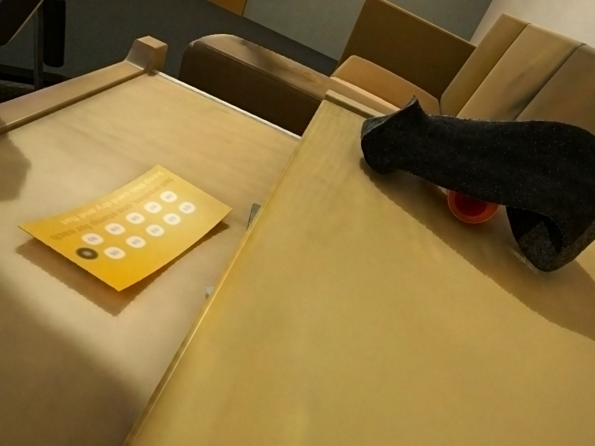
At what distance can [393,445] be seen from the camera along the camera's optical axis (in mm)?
133

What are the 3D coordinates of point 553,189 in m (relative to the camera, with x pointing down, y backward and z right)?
(-0.018, -0.234, 0.135)

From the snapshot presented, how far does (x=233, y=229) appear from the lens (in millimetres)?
255

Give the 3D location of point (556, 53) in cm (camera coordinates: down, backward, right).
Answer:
(-41.0, -107.3, 62.9)

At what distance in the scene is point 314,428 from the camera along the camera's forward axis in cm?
12.9

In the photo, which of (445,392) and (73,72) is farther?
(73,72)

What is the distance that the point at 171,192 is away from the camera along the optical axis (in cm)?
25.3

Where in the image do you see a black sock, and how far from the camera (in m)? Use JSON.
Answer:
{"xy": [545, 181], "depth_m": 0.238}

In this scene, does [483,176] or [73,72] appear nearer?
[483,176]

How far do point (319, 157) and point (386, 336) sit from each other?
0.460ft

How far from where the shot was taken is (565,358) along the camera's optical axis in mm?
202

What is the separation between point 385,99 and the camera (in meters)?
1.74

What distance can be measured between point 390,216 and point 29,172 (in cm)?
18.7

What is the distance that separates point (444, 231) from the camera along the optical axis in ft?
0.86

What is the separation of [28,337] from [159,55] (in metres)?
0.29

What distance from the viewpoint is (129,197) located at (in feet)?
0.79

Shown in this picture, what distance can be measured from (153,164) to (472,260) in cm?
19.4

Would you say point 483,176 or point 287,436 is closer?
point 287,436
